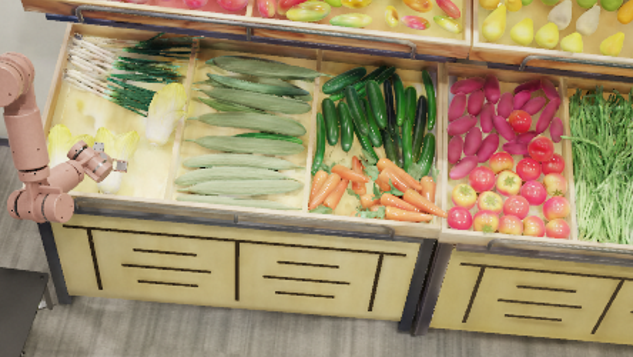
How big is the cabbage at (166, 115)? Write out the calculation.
True size ~ 16.9 cm
Edge pixels: (166, 86), (166, 142)
Apparent size = 142 - 86 = 56 px
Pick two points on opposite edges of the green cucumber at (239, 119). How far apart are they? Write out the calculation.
True size ~ 32.2 cm
Edge pixels: (201, 115), (306, 128)
Apparent size = sqrt((306 - 201)**2 + (128 - 115)**2) = 106 px
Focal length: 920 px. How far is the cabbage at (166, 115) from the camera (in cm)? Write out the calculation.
Depth = focal length * true size / apparent size = 920 * 16.9 / 56 = 277.6 cm
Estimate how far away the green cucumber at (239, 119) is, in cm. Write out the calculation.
Depth = focal length * true size / apparent size = 920 * 32.2 / 106 = 279.5 cm
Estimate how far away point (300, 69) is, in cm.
287.2
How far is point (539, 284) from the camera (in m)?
2.921
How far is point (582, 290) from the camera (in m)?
2.938
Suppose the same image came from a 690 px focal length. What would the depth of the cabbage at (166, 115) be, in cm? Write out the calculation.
Depth = focal length * true size / apparent size = 690 * 16.9 / 56 = 208.2 cm
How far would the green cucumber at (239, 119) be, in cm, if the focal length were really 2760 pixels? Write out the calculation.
Depth = focal length * true size / apparent size = 2760 * 32.2 / 106 = 838.4 cm
